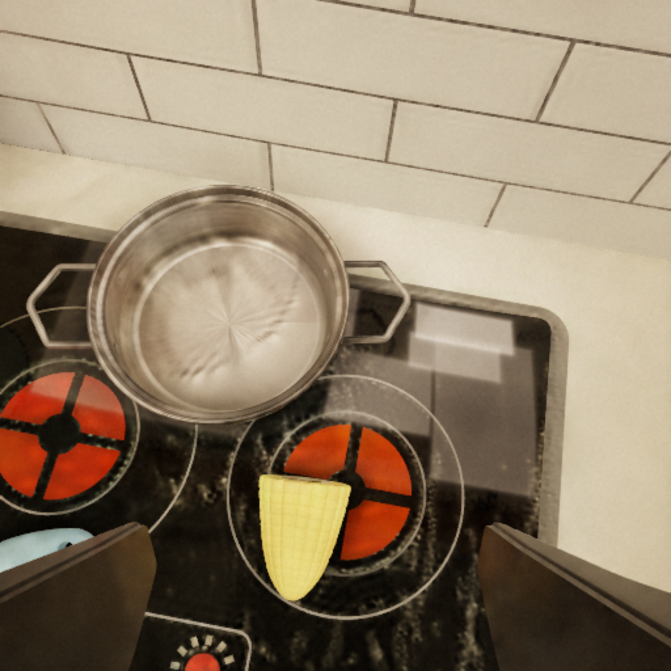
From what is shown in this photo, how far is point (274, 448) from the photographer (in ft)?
0.834

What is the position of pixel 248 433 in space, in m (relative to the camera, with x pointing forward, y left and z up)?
(0.256, 0.034, -0.039)

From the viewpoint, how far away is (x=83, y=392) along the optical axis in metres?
0.260

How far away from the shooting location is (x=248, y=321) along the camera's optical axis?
0.271 metres

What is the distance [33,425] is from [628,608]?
243 mm

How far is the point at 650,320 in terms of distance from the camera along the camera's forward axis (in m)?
0.283

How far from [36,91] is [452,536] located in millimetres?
243

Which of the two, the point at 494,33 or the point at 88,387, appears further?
the point at 88,387

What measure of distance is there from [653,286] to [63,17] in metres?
0.260

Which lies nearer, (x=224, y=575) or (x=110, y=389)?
(x=224, y=575)

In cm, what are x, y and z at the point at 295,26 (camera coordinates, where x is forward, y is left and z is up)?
(20.9, 1.3, 10.0)

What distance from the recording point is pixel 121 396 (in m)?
0.260

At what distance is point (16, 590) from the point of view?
68 millimetres

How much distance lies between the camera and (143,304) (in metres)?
0.273

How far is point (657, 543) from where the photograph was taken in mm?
250

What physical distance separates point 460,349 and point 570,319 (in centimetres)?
5.3

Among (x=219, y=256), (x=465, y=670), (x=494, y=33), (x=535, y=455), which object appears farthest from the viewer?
(x=219, y=256)
